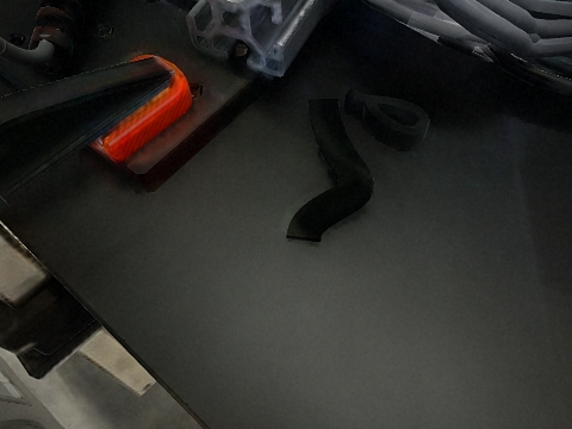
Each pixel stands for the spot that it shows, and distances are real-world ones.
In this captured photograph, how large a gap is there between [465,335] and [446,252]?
2.7 cm

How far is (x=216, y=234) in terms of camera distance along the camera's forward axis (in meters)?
0.164

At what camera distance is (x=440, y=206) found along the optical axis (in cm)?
16.6

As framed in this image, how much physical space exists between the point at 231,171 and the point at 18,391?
704 mm

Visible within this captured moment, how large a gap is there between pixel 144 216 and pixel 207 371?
0.191ft

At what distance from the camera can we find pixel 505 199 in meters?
0.166

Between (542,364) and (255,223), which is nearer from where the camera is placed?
(542,364)

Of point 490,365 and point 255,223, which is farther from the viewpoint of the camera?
point 255,223

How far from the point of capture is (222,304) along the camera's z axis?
5.98 inches

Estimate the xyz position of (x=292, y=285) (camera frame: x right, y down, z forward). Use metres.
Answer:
(0.002, 0.022, 0.154)

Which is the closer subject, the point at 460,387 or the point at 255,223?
the point at 460,387

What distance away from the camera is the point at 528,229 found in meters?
0.161

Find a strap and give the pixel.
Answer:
[340,161]

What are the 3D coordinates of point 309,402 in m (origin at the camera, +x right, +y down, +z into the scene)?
(0.006, 0.053, 0.137)

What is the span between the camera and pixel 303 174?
17.4 centimetres

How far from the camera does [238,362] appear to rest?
0.469 ft

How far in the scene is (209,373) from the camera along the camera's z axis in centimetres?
14.2

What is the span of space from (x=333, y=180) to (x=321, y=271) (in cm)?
3.5
